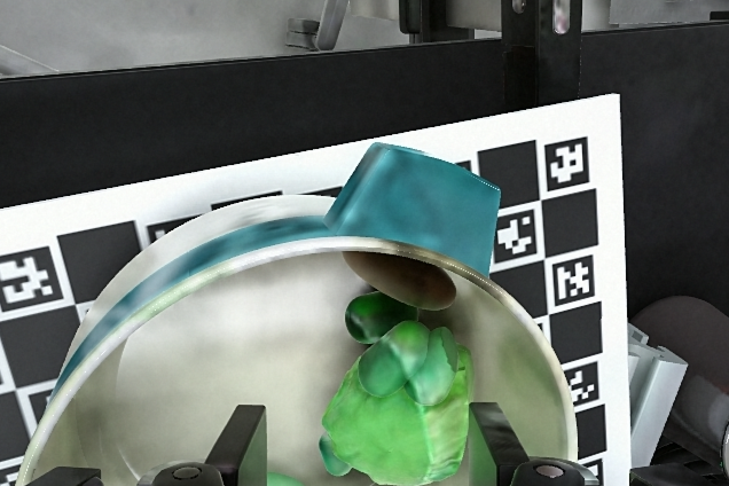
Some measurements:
How far do the fingertips need to slide left or right to match up with the green toy @ (415, 441)?
=> 0.5 in to the right
am I lined up on point (410, 472) to within 0.3 in
a) No
b) Yes
=> a
how far ahead along the gripper direction is the green toy @ (415, 441)
a) 0.5 in
b) 1.0 in
c) 2.1 in
=> a
How far back from the lens is point (410, 472)?
a) 7.1 in
b) 12.6 in
=> a
